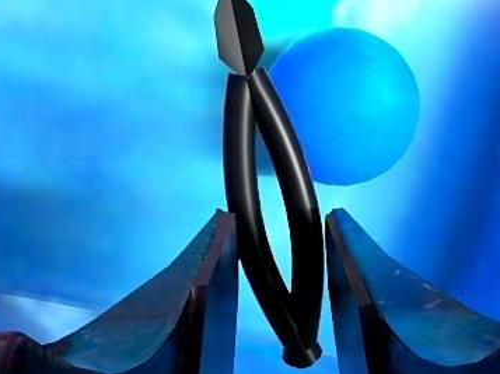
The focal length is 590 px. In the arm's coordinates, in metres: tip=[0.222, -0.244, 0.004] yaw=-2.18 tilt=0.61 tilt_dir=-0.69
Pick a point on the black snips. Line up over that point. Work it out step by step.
Black snips: pixel (241, 122)
Going straight down, the gripper lands at: (262, 119)
Offset right in the picture ≈ -0.008 m
Offset up in the picture ≈ 0.020 m
Picture right, in the arm's axes = (cos(yaw), sin(yaw)) = (cos(-2.18), sin(-2.18)) = (-0.572, -0.820)
Picture up, in the arm's axes = (-sin(yaw), cos(yaw)) = (0.820, -0.572)
Move = offset right * picture right + offset up * picture up = -0.008 * (-0.572, -0.820) + 0.020 * (0.820, -0.572) = (0.021, -0.005) m
New position = tip + move = (0.222, -0.244) + (0.021, -0.005) = (0.243, -0.249) m
Length of the move = sqrt(0.021^2 + (-0.005)^2) = 0.022 m
Lined up already (within 0.02 m)? 0.022 >= 0.02, so no
